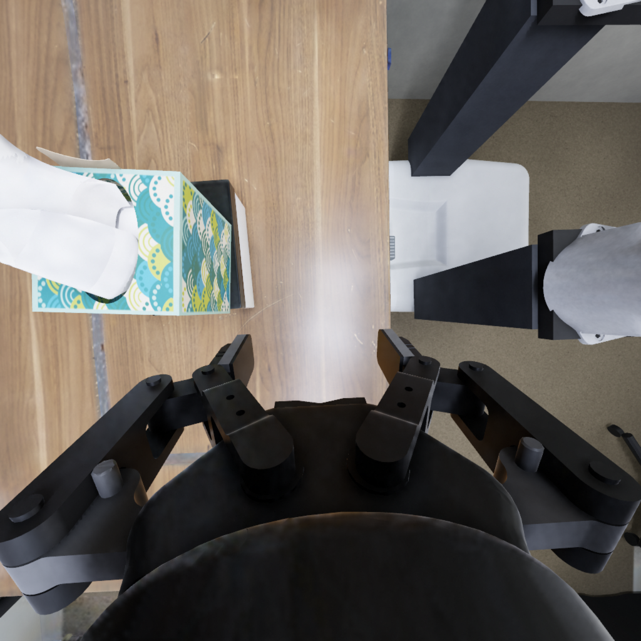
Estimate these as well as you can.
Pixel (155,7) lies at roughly sixteen inches from the camera.
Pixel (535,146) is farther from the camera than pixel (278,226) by thirty-five inches.
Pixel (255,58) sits sixteen inches from the camera.
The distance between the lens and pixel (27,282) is sixteen inches.
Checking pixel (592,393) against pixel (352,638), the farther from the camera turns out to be pixel (592,393).
